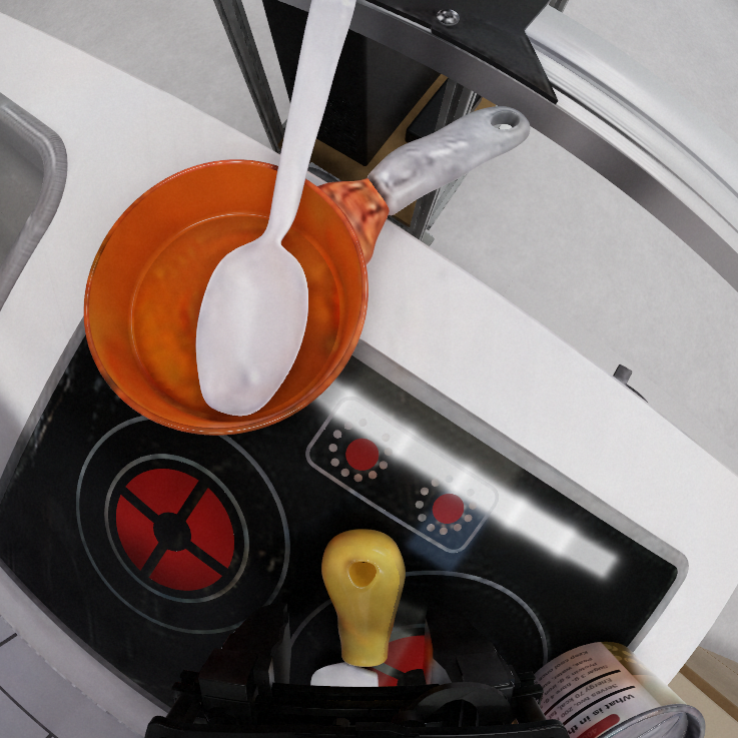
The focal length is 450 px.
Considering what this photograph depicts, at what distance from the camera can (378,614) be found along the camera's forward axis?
0.136 metres

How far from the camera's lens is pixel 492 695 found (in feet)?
0.288

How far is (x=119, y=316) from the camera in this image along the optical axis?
13.7 cm

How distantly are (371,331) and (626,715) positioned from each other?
6.57 inches

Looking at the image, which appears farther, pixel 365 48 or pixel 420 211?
pixel 420 211

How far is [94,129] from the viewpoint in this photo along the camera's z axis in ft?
0.541

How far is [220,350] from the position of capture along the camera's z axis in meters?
0.143

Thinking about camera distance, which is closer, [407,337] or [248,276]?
[248,276]

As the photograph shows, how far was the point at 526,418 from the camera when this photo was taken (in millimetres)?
162

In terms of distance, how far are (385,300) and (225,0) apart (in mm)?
381

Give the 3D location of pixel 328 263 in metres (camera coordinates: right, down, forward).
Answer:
(-0.014, -0.037, 0.158)

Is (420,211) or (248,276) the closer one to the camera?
(248,276)

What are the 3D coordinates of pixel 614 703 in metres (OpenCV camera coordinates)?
(0.083, 0.119, 0.112)

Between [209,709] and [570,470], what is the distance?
0.480 ft

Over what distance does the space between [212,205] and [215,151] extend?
0.034m

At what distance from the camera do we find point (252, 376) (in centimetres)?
14.4

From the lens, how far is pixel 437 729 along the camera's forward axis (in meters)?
0.080
